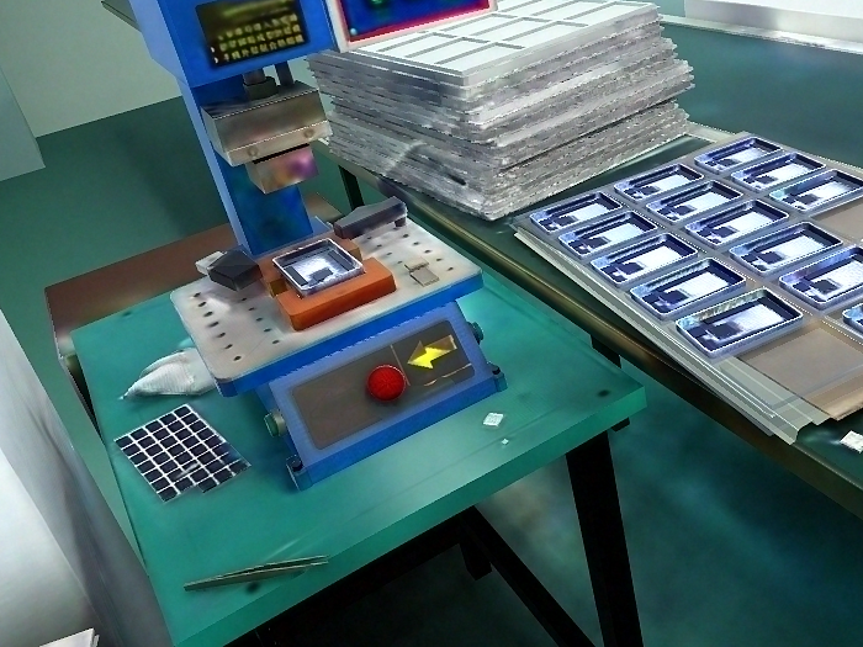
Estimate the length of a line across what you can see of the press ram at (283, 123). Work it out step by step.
Actual size ≈ 10.6 cm
Edges: (214, 148), (324, 109)
Apparent size = √((324 − 214)² + (148 − 109)²) = 117 px
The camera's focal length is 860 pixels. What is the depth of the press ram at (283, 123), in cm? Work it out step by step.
Distance = focal length × actual size ÷ apparent size = 860 × 10.6 ÷ 117 = 77.9 cm
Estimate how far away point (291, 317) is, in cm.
80.6
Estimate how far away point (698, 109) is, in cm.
139.1
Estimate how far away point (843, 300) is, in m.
0.796
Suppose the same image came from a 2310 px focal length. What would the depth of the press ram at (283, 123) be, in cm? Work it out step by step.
Distance = focal length × actual size ÷ apparent size = 2310 × 10.6 ÷ 117 = 209.3 cm
